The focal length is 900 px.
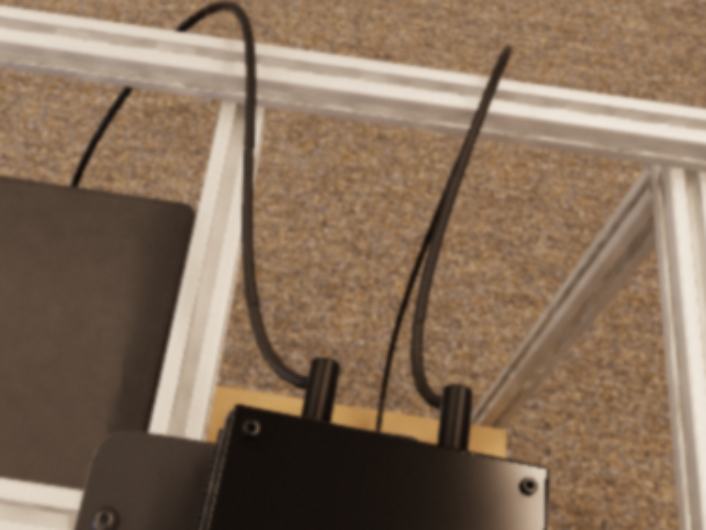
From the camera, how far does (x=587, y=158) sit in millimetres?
1054

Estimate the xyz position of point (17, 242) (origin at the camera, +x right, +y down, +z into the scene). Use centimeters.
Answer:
(-16.1, -1.1, 42.3)

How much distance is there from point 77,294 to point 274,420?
20.5 centimetres

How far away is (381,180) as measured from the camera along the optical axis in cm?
100.5

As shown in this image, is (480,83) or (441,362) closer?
(480,83)

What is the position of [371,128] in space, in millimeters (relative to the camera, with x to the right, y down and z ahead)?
(21, -157, 1038)

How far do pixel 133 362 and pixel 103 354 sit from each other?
1.4 centimetres

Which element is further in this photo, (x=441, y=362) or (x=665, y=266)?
(x=441, y=362)

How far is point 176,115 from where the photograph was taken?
1.014 metres

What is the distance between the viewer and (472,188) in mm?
1015

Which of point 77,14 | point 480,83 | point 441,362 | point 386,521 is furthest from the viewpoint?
point 77,14

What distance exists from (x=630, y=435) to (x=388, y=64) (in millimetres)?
618

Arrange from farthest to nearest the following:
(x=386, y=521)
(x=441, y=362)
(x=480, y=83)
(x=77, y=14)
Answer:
(x=77, y=14), (x=441, y=362), (x=480, y=83), (x=386, y=521)

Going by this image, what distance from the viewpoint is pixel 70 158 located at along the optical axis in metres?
0.969

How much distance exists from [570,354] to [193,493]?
69.8 centimetres

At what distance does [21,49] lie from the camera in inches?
14.75

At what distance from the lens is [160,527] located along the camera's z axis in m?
0.279

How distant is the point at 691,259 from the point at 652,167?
60 mm

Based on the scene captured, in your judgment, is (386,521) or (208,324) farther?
(208,324)

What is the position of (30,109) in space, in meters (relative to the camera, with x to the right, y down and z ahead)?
(-0.363, -0.175, 0.993)

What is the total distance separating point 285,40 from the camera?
3.567ft

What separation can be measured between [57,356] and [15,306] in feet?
0.108

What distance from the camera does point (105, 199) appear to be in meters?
0.441
